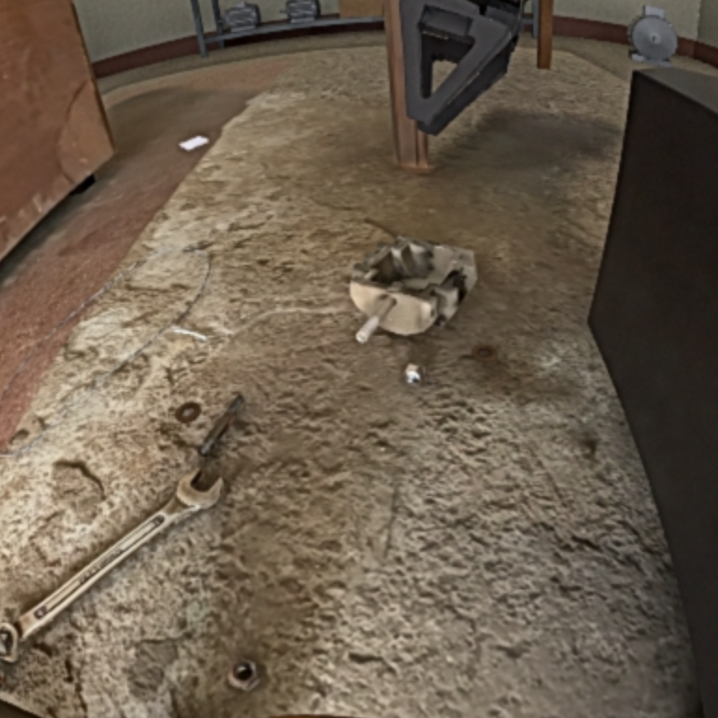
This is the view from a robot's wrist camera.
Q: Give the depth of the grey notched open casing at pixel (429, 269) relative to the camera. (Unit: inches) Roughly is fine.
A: Roughly 20 inches.
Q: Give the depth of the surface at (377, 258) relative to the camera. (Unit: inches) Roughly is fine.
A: Roughly 19 inches.
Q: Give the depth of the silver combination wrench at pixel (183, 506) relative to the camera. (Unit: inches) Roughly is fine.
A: Roughly 13 inches.
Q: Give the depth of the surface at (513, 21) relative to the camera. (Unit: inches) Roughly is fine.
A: Roughly 10 inches.
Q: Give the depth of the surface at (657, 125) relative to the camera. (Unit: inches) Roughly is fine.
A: Roughly 10 inches.
